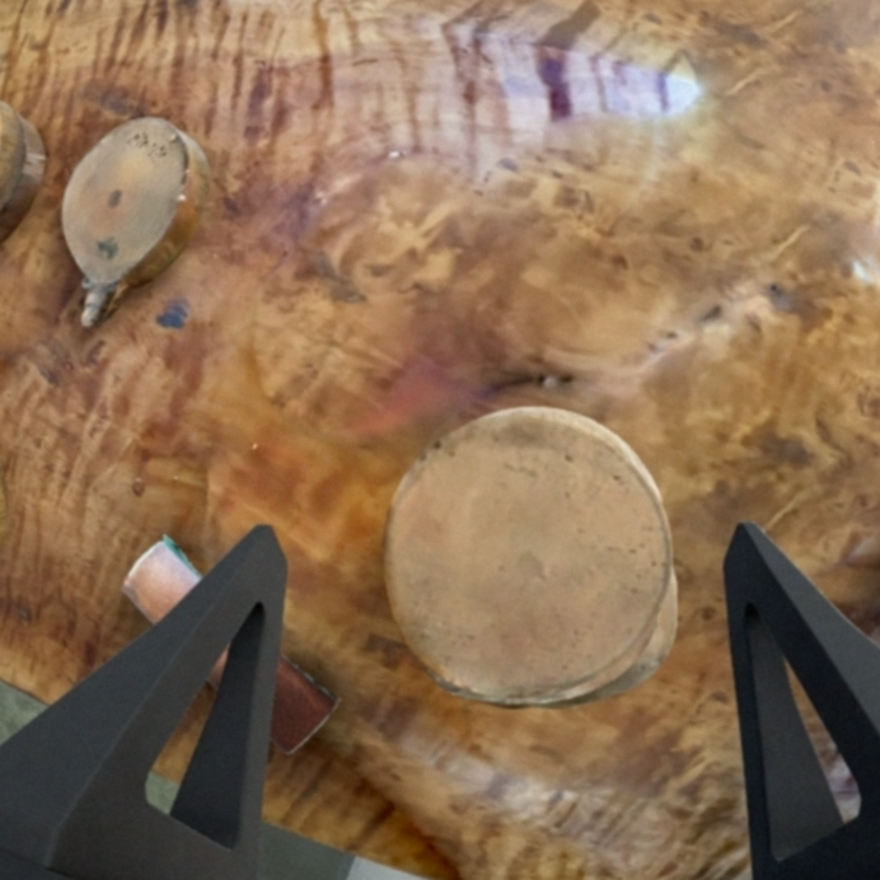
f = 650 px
### L/R offset to the point at x=641, y=357 from the tips? Round it.
2 inches to the right

### Tell me the sideways offset of the point at x=856, y=543 relative to the end effector. Round it.
6 inches to the right

### In the direction the gripper is pointing, how far off is the point at x=641, y=357? Round it.
~5 inches

### how much further forward from the gripper tips to the point at x=856, y=543
Round it.
~3 inches

